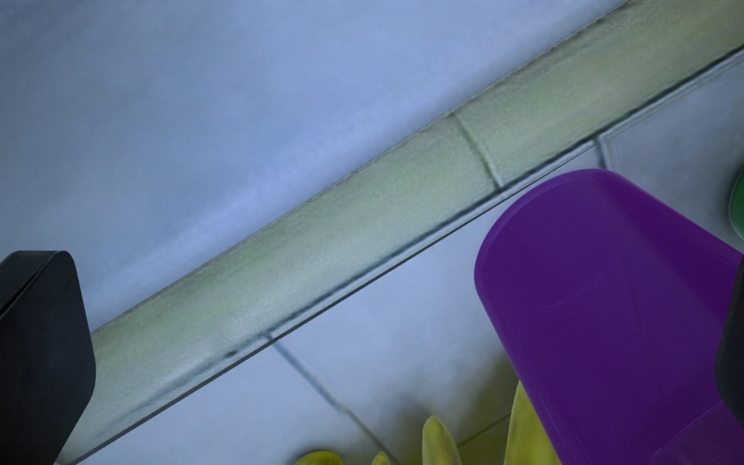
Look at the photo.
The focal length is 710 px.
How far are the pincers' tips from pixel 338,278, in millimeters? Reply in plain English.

From the end effector fingertips to pixel 338,278 it is 96 millimeters.

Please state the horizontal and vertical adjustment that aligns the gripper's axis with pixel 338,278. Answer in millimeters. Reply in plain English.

To line the gripper up with pixel 338,278 in its own frame, it should move 14 millimeters left and 46 millimeters down.

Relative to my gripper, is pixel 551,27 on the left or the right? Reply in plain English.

Relative to the end effector, pixel 551,27 falls on the right.

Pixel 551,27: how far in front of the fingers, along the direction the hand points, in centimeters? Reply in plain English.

Pixel 551,27 lies ahead of the gripper tips, along the gripper axis, by 11.1 centimeters.

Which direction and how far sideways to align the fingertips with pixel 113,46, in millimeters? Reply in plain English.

Seen from the wrist camera, pixel 113,46 is offset from the fingertips by 101 millimeters left.

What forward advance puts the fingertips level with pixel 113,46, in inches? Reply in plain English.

For the fingertips to be even with pixel 113,46, the arm must advance 6.9 inches.

